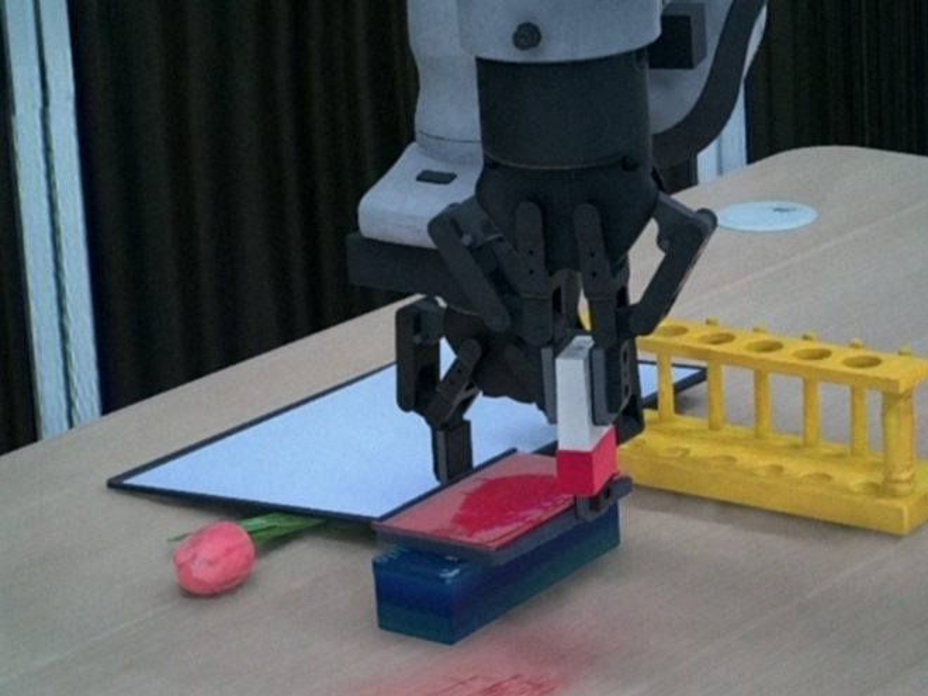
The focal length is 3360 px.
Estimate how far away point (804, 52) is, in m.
2.862
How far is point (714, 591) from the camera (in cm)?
177.1
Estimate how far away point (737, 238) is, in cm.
239.6
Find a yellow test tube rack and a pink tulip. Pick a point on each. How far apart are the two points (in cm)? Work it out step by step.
Yellow test tube rack: at (871, 499), depth ≈ 183.9 cm
Pink tulip: at (210, 547), depth ≈ 178.9 cm
Offset across the image ≈ 35.7 cm
Depth offset = 183.9 - 178.9 = 5.0 cm
Distance = sqrt(offset across the image^2 + depth offset^2) = sqrt(35.7^2 + 5.0^2) = 36.0 cm
